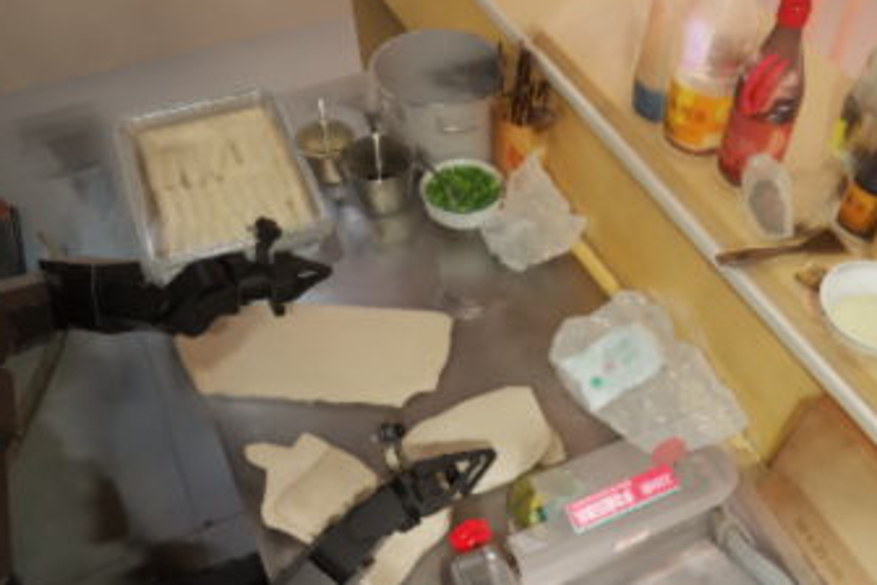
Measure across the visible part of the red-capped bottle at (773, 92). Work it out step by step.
True size ~ 10.1 cm
Opposite edges: (736, 80), (800, 102)
Size in pixels = sqrt((800 - 736)**2 + (102 - 80)**2) = 68 px
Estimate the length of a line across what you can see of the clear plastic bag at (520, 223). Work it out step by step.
True size ~ 17.7 cm
Opposite edges: (489, 247), (560, 193)
Size in pixels = sqrt((560 - 489)**2 + (247 - 193)**2) = 89 px
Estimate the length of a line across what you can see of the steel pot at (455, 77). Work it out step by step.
True size ~ 25.0 cm
Opposite edges: (375, 97), (498, 97)
Size in pixels = 498 - 375 = 123 px
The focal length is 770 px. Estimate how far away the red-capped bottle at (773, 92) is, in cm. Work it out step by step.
Depth = focal length * true size / size in pixels = 770 * 10.1 / 68 = 114.4 cm
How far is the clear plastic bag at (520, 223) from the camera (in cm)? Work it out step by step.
Depth = focal length * true size / size in pixels = 770 * 17.7 / 89 = 153.1 cm
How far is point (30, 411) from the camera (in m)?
2.215
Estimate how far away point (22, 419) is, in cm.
219.0
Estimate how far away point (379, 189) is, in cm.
156.6
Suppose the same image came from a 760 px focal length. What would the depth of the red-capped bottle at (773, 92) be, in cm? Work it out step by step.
Depth = focal length * true size / size in pixels = 760 * 10.1 / 68 = 112.9 cm
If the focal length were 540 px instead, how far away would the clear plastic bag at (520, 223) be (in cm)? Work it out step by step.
Depth = focal length * true size / size in pixels = 540 * 17.7 / 89 = 107.4 cm
